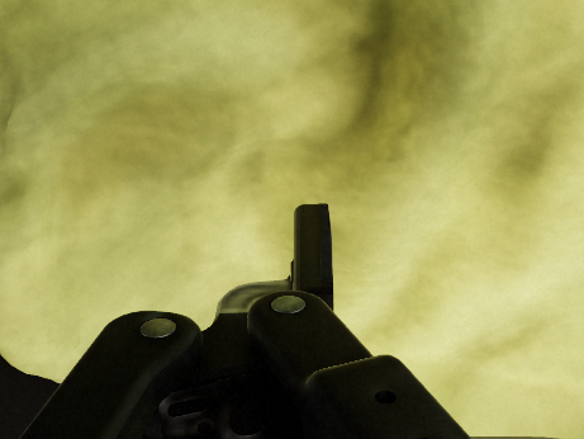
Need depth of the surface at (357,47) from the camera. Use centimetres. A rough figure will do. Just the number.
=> 18
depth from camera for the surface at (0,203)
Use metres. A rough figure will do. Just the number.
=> 0.17
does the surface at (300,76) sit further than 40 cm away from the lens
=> No
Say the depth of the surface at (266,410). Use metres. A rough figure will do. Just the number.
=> 0.13
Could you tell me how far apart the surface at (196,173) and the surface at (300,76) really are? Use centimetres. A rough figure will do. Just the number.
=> 3
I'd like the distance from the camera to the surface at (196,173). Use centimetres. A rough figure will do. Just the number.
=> 18
